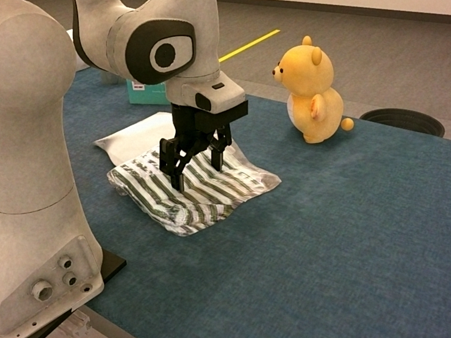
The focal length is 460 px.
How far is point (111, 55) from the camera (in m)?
0.610
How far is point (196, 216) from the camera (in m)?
0.750
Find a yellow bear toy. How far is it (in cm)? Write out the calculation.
Location: (299, 70)
Edge pixels: (293, 47), (328, 137)
Span in the image = sqrt((328 - 293)^2 + (137 - 47)^2) = 97 px
Physical span ≈ 19.8 cm
Depth = focal length * physical span / span in the image = 460 * 19.8 / 97 = 93.9 cm
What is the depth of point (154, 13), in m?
0.599
